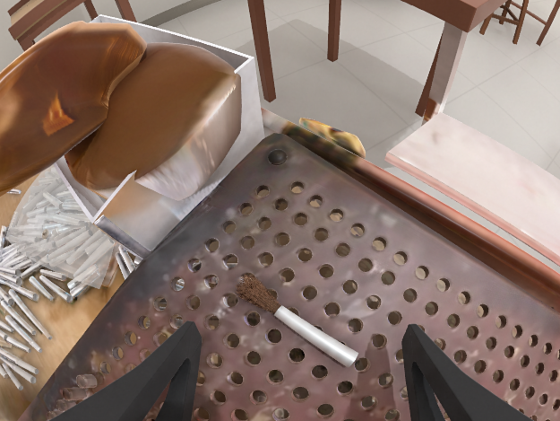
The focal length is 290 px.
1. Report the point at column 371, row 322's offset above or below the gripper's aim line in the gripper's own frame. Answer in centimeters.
1.6 centimeters down
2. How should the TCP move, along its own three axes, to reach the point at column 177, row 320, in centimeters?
8.6 centimeters left, 6.0 centimeters down and 4.4 centimeters forward
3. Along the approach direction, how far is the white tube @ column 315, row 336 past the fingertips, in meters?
about 0.009 meters
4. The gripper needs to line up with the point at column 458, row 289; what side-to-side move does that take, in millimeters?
82 millimeters right
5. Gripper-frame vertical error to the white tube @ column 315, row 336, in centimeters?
1.3 centimeters down
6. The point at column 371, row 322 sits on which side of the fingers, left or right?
right
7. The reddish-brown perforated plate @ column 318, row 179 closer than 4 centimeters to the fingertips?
no
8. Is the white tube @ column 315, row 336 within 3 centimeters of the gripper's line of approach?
yes
